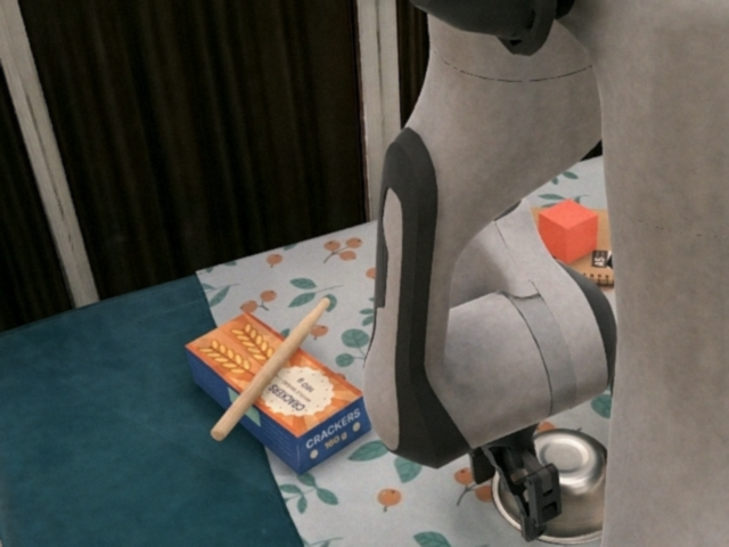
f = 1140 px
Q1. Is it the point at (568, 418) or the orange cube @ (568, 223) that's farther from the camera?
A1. the orange cube @ (568, 223)

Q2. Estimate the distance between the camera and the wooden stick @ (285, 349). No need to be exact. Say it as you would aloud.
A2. one hundred seventeen centimetres

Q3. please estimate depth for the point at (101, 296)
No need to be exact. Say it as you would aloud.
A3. one hundred seventy-two centimetres

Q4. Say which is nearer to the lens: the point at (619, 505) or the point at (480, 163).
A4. the point at (619, 505)

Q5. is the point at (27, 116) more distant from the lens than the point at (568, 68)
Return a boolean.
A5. true

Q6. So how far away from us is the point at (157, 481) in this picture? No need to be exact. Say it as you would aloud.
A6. one hundred twelve centimetres

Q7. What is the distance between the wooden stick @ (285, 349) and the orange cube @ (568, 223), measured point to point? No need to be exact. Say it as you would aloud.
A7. thirty-eight centimetres

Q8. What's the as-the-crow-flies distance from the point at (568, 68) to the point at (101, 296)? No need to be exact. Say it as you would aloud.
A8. one hundred twenty-four centimetres

